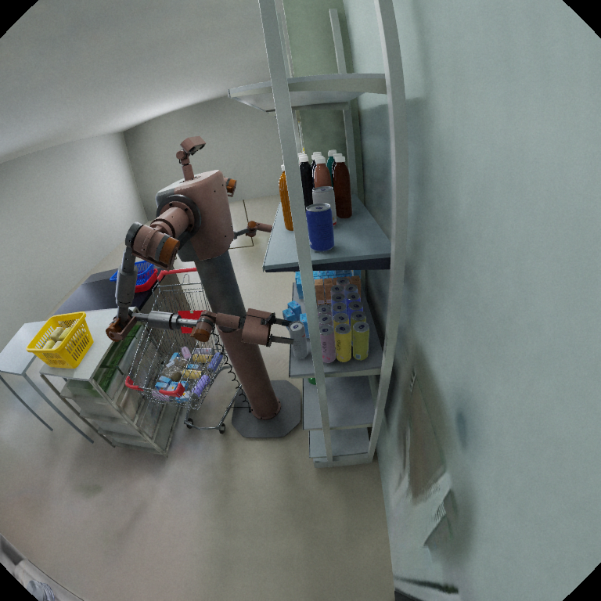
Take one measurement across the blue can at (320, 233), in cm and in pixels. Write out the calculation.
True span ≈ 12.7 cm
Edges: (317, 203), (323, 251)
Span in the image = √((323 − 317)² + (251 − 203)²) = 48 px
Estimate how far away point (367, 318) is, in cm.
111.7
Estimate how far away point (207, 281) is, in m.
1.115
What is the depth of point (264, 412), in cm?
168.3
